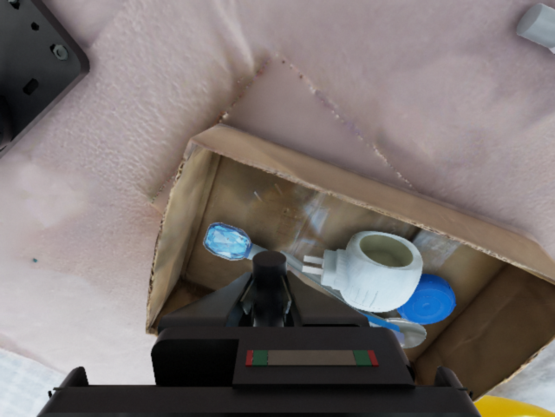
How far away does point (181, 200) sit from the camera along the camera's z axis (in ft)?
0.712

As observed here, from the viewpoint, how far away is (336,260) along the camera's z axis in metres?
0.247

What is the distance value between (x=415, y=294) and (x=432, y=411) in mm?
220

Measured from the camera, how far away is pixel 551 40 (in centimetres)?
17.8

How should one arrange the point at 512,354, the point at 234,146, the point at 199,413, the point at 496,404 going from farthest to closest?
the point at 496,404 → the point at 512,354 → the point at 234,146 → the point at 199,413

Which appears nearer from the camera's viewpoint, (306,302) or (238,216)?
(306,302)

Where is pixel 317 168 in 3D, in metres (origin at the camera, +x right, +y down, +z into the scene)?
(0.027, -0.026, 0.212)

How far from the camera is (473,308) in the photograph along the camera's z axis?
278mm

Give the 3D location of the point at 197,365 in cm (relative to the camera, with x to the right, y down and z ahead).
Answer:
(-2.3, 4.5, 9.1)

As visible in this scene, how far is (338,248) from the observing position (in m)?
0.274

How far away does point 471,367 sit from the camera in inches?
10.28

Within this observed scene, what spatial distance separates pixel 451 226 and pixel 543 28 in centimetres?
11.9

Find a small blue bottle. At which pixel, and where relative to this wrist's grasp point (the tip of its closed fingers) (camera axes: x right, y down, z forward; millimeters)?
(231, 248), offset (-35, -8, 92)

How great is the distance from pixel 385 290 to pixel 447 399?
0.160 m

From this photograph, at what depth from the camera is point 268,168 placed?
6.95 inches

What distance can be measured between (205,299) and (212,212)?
15.9cm

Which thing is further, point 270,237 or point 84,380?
point 270,237

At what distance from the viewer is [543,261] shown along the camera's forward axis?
0.696ft
